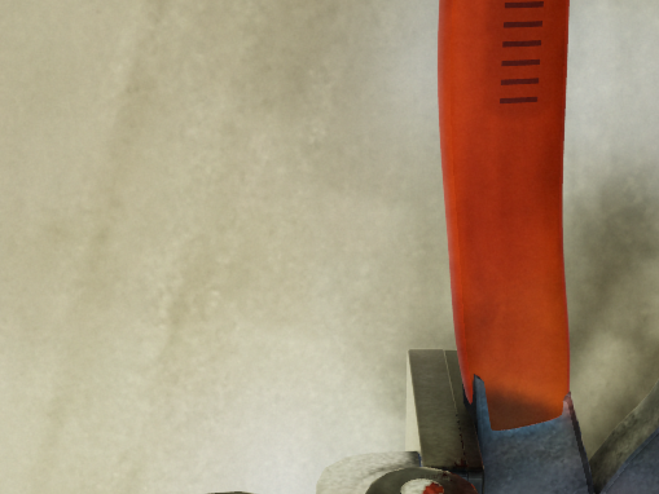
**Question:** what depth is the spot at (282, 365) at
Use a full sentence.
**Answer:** The camera sees the spot at (282, 365) at a depth of 18.0 centimetres.

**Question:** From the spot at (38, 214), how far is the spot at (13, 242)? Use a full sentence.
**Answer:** As the crow flies, the spot at (38, 214) to the spot at (13, 242) is 0.6 centimetres.

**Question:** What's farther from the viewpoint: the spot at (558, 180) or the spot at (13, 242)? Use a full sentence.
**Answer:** Of the spot at (558, 180) and the spot at (13, 242), the more distant from the viewpoint is the spot at (13, 242).

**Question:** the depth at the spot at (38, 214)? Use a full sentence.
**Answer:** The range from the camera to the spot at (38, 214) is 17.1 centimetres.

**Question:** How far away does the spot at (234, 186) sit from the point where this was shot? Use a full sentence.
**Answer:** The depth of the spot at (234, 186) is 16.8 centimetres.

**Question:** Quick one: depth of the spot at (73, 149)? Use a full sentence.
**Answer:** The distance from the camera to the spot at (73, 149) is 16.7 centimetres.

